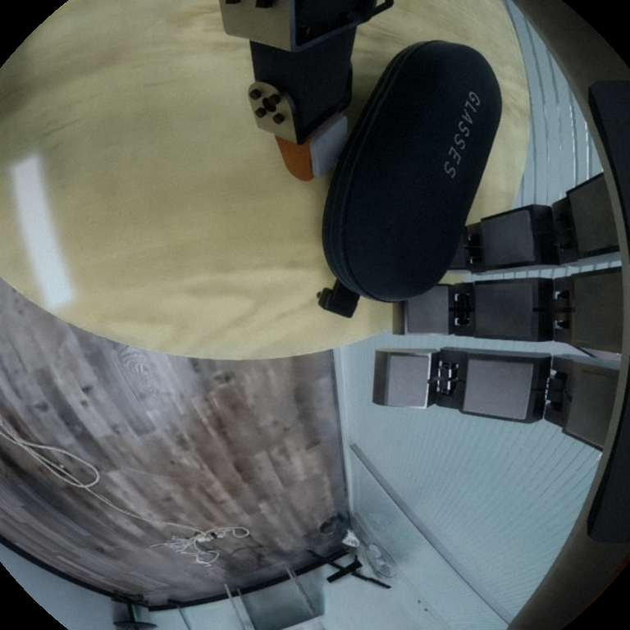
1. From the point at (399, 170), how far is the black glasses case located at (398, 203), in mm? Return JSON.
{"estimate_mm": 13}
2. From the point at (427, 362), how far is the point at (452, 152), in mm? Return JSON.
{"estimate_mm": 98}
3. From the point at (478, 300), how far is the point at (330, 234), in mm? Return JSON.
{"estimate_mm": 86}
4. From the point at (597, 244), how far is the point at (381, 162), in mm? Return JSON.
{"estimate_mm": 92}
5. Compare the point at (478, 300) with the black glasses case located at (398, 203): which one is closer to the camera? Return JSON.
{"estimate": "black glasses case located at (398, 203)"}
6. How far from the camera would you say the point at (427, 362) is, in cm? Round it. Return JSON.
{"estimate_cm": 13}
